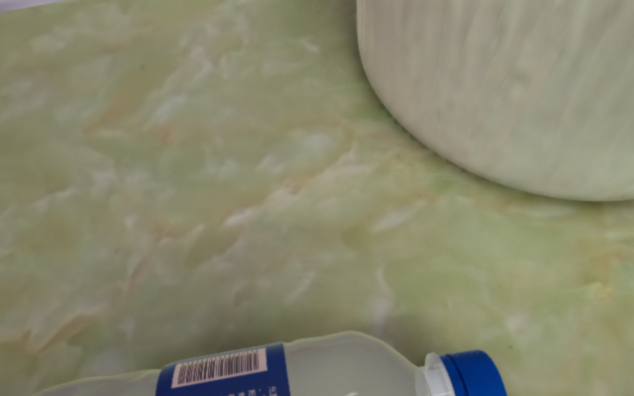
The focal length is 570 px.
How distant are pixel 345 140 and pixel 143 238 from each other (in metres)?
0.11

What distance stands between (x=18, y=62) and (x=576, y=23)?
0.958 ft

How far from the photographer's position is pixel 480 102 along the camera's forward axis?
23.3 cm

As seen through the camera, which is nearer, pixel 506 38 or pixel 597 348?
pixel 506 38

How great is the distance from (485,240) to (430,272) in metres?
0.03

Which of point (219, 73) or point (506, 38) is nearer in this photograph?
point (506, 38)

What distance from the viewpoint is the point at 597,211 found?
0.27 metres

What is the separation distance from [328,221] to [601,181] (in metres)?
0.12

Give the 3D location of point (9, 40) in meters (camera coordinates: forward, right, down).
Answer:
(0.335, -0.181, -0.093)

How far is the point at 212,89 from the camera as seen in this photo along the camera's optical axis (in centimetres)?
31.0

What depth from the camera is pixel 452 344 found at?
23.3 cm

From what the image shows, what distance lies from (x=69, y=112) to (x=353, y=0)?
0.580ft

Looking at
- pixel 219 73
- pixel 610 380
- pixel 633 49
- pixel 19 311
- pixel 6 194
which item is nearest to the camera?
pixel 633 49

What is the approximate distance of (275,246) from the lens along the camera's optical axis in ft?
0.85

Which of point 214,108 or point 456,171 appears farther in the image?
point 214,108

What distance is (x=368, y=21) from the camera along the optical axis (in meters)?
0.28

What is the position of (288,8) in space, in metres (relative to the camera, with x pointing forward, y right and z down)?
(0.344, -0.017, -0.115)

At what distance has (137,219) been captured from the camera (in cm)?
26.8

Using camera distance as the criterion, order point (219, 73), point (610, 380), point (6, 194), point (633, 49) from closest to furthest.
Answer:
point (633, 49) → point (610, 380) → point (6, 194) → point (219, 73)

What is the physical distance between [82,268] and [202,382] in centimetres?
11.1

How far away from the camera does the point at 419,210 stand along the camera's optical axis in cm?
26.7

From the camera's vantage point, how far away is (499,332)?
235mm

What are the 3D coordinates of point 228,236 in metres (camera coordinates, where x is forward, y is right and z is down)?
(0.262, -0.041, 0.018)
